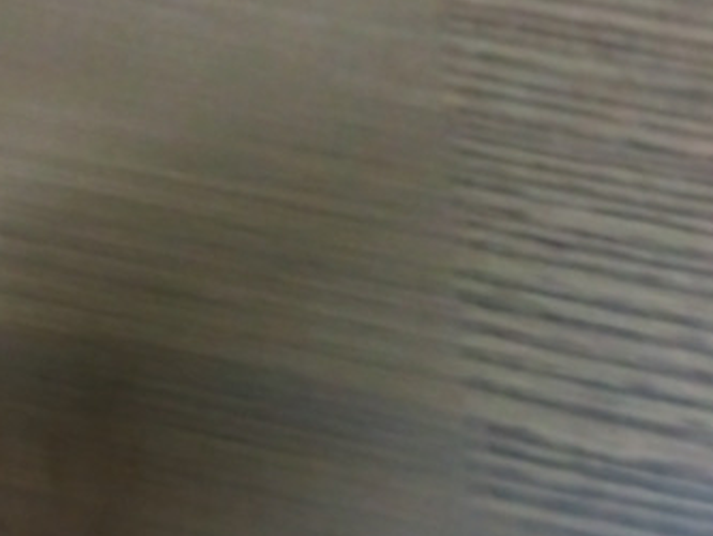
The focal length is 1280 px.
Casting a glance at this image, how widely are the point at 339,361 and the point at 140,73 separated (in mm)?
46

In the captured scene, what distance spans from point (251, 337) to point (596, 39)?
2.39 inches

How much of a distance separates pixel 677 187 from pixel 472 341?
3.3 cm

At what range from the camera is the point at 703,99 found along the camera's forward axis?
0.164 m

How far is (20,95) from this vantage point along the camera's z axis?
158 mm

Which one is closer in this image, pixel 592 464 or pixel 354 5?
pixel 592 464

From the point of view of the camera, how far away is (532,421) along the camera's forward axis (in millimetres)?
142

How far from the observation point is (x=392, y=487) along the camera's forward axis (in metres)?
0.137

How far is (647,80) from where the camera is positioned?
16.5 cm

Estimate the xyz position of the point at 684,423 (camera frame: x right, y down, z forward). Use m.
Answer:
(0.036, 0.017, 0.143)

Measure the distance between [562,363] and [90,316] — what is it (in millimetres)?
54

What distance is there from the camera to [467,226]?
15.3 cm

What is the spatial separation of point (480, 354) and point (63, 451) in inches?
1.88

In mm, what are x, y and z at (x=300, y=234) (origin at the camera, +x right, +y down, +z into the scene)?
(-7, -4, 151)

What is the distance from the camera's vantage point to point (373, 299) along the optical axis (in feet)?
0.484

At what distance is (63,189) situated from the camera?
152 millimetres

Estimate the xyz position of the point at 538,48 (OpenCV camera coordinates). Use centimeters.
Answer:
(2.3, -2.8, 16.6)

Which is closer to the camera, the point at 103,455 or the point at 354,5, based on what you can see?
the point at 103,455

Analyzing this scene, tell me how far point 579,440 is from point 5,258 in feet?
0.225

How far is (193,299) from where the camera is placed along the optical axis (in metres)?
0.146
